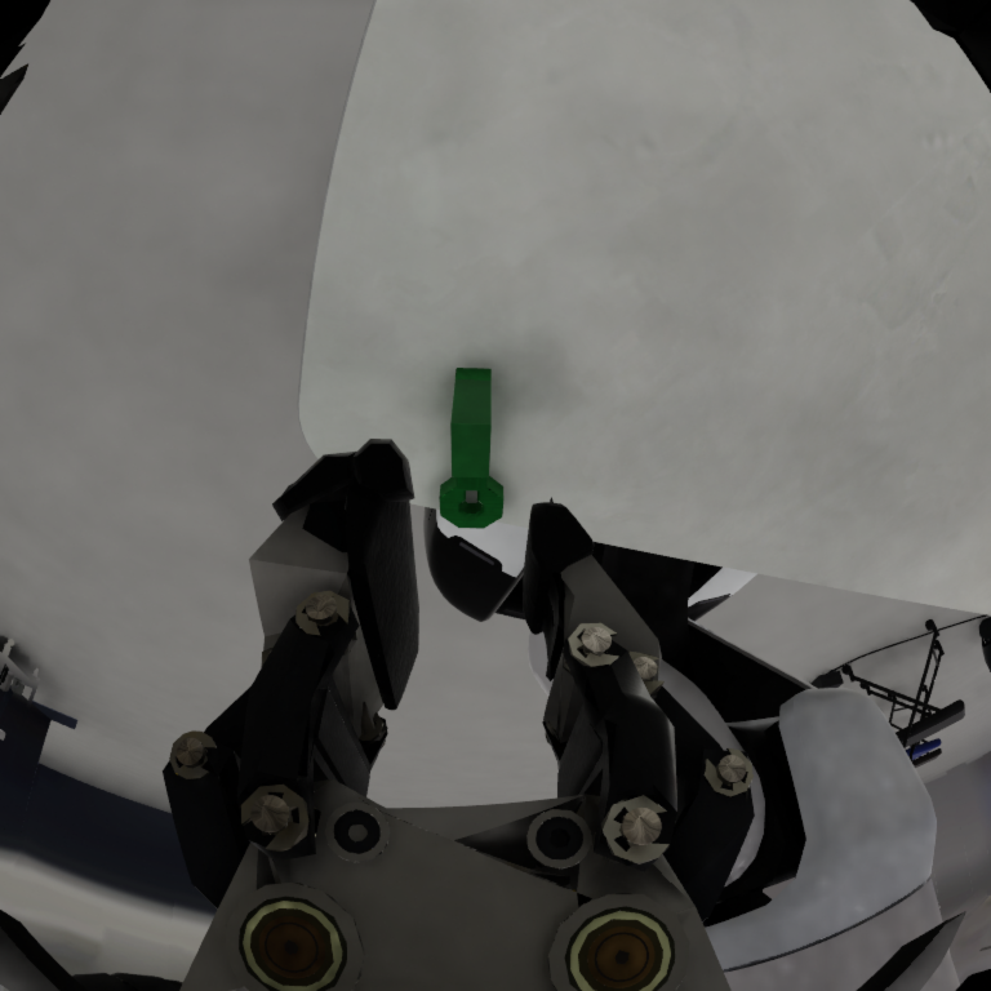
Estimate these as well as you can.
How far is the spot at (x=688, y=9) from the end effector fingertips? approximately 15.2 centimeters
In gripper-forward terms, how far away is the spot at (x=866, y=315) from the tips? approximately 5.8 centimeters
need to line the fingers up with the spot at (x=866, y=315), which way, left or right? right
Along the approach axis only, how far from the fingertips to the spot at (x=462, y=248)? approximately 5.8 centimeters
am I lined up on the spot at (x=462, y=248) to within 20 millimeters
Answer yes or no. no
